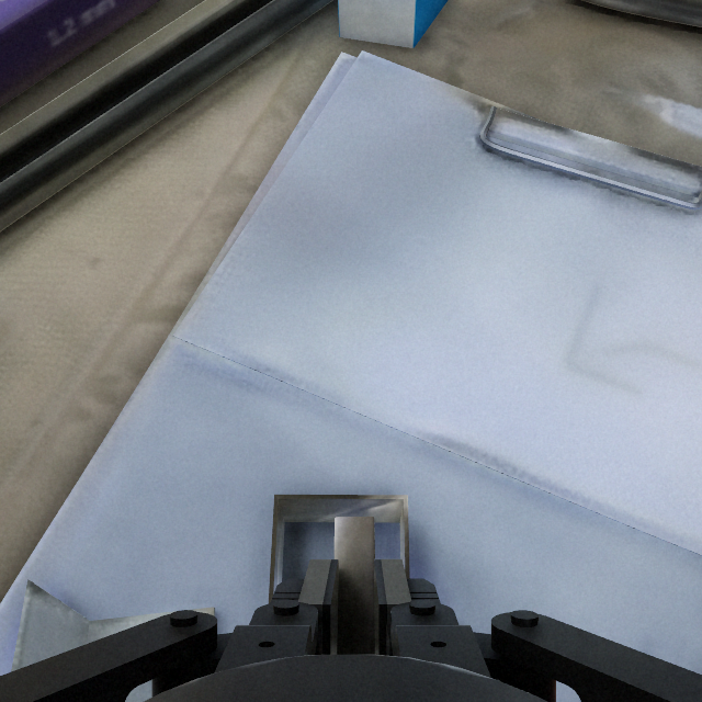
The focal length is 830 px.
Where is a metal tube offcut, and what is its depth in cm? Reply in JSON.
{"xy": [283, 513], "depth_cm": 26.3}
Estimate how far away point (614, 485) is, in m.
0.275
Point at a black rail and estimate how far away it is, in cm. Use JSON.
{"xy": [156, 90], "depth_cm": 36.2}
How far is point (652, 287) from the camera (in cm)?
31.2
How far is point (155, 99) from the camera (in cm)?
36.1
